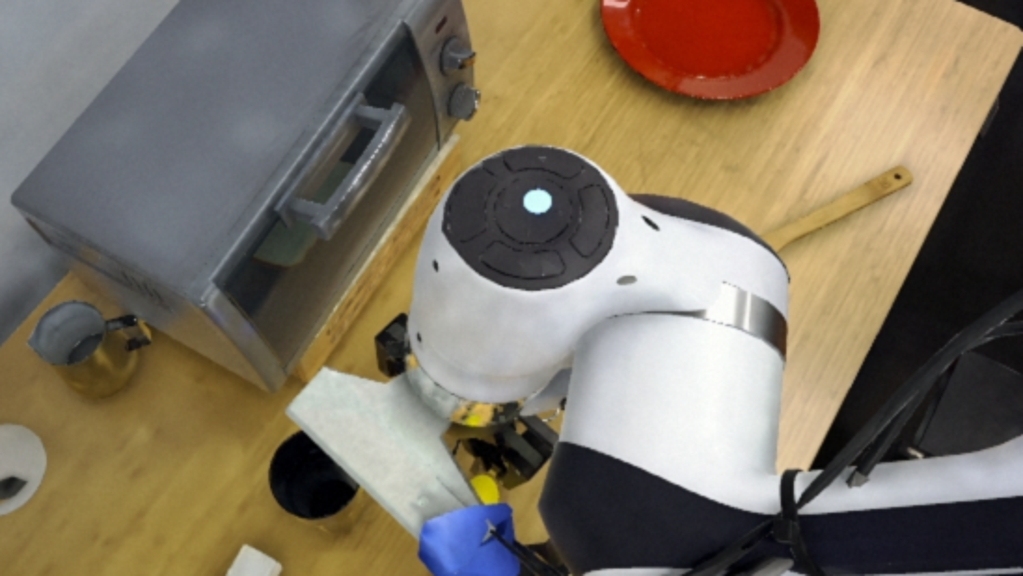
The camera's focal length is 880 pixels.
Question: How wide is the metal container at (95, 368), so I know how far to open the claw?
Answer: 107 millimetres

Question: which of the wooden spatula at (800, 230) and the gray toaster oven at (204, 155) does the camera see from farther away
Answer: the wooden spatula

Question: In the actual world, the gray toaster oven at (204, 155) is how far from the wooden spatula at (800, 230)?
Answer: 624 millimetres

